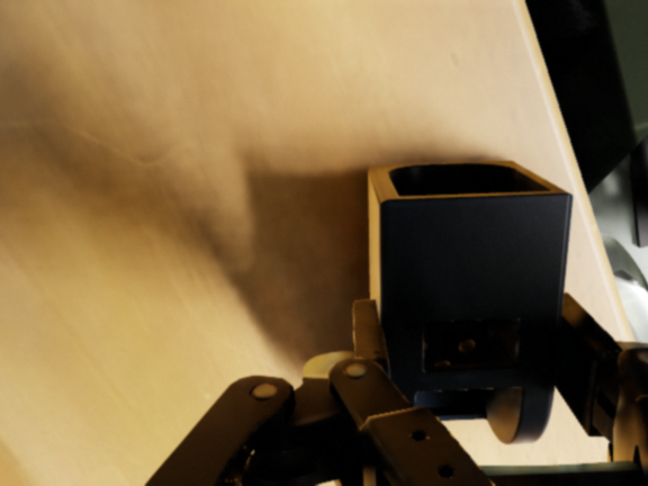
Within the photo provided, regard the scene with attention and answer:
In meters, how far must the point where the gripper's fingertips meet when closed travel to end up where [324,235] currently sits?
0.048

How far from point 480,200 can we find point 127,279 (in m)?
0.115

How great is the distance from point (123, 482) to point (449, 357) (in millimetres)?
124

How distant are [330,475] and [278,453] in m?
0.012

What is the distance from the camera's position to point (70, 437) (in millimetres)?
208

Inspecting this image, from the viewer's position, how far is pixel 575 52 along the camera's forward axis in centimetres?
27.4

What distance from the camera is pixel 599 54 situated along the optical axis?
0.273 meters

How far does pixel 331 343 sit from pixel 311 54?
91mm

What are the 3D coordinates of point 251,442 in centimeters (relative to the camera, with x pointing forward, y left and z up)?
(10.2, 1.2, -3.4)

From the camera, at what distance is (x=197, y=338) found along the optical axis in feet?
0.642

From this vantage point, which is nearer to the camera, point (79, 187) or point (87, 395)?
point (79, 187)

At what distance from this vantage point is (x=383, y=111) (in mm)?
173

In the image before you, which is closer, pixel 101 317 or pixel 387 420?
pixel 387 420

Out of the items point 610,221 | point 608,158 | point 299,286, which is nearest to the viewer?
point 299,286

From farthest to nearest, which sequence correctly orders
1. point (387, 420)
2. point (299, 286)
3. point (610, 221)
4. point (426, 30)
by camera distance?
point (610, 221) → point (299, 286) → point (426, 30) → point (387, 420)

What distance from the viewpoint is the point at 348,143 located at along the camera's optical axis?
17.6 cm

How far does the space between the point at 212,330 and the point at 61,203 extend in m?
0.061

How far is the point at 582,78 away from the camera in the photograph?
27.9cm

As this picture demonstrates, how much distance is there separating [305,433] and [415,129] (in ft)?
0.322

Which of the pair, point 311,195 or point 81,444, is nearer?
point 311,195

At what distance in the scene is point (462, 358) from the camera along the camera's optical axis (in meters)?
0.187

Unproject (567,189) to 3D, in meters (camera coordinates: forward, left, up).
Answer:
(0.179, -0.075, 0.016)

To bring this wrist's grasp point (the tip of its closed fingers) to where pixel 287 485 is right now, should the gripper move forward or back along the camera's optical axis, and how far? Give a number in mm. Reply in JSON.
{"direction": "back", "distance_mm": 53}

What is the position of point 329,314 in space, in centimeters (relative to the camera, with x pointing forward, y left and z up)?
(19.3, -0.2, -2.3)

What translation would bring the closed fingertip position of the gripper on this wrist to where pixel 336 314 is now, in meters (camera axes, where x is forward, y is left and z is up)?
(0.025, 0.033, 0.000)

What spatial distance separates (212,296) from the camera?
0.627 feet

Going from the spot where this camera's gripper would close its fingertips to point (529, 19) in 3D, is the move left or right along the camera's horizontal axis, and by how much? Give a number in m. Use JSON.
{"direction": "right", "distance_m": 0.021}
